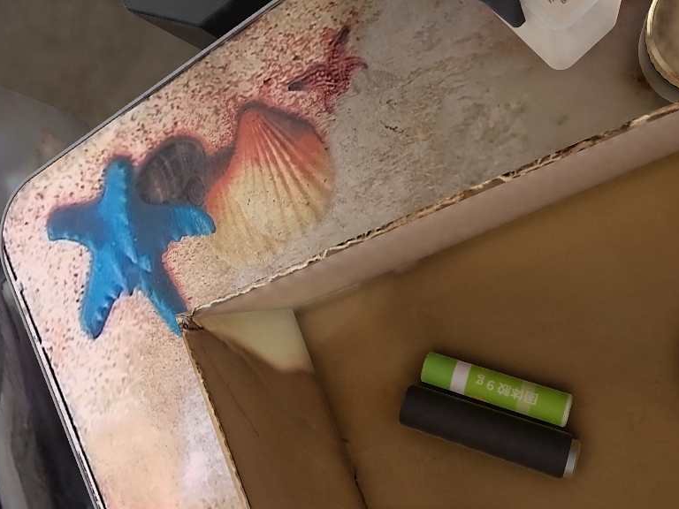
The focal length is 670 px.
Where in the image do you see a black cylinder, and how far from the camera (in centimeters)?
(494, 433), 30.1 centimeters

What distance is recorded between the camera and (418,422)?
31.3cm

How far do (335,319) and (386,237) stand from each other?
115 mm

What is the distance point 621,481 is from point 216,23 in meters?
0.512

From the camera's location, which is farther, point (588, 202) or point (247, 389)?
point (588, 202)

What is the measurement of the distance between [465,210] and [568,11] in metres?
0.080

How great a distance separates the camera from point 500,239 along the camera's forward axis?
1.048ft

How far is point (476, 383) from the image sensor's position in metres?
0.309

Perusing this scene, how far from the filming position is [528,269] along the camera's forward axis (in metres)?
0.316

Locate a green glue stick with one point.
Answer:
(497, 391)

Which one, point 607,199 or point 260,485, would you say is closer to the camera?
point 260,485

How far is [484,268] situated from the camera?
322mm

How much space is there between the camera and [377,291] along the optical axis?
0.339 m

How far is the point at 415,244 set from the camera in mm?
283

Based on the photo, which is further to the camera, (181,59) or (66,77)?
(66,77)

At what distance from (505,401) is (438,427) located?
0.105ft

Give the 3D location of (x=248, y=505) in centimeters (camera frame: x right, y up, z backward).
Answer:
(-3.4, -9.4, -24.8)

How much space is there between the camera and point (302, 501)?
0.937 feet

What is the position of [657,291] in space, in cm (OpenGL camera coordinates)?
(13.8, -1.6, -29.8)
